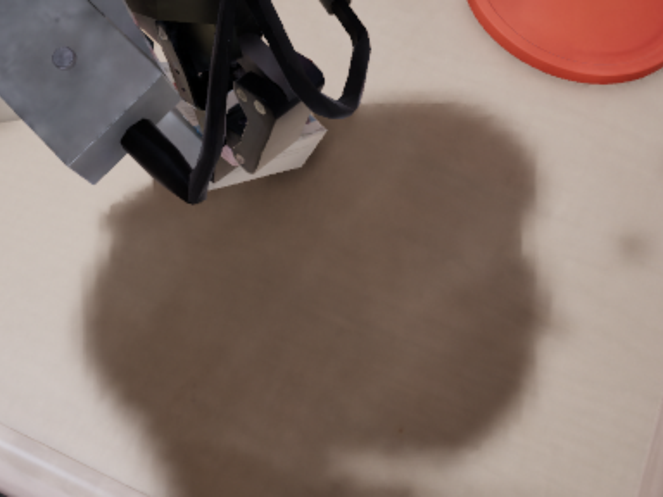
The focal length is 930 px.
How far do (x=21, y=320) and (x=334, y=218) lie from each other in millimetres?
179

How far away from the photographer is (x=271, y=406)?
477mm

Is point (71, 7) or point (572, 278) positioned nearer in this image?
point (71, 7)

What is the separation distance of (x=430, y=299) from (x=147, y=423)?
0.548 ft

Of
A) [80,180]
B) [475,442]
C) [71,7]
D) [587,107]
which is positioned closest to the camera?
[71,7]

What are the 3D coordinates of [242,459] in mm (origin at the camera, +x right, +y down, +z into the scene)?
(-44, 105, 463)

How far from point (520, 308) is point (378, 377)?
0.092 m

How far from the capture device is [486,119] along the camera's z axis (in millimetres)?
578

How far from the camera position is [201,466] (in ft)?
1.504

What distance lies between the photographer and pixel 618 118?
0.594m

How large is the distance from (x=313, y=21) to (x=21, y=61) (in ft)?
1.183

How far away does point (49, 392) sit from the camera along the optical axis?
463mm

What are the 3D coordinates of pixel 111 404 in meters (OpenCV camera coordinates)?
(-0.110, 0.078, 0.465)

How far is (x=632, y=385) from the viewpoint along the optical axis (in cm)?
51.4

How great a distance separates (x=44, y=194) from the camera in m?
0.511

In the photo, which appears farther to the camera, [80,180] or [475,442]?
[80,180]

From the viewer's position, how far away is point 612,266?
21.45 inches

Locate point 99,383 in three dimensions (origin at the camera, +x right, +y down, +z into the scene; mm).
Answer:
(-117, 69, 469)

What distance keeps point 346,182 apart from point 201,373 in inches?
5.63

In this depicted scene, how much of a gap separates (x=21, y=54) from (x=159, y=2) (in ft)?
0.249

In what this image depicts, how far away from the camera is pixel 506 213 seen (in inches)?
21.66

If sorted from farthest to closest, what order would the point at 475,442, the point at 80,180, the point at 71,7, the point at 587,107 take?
the point at 587,107, the point at 80,180, the point at 475,442, the point at 71,7
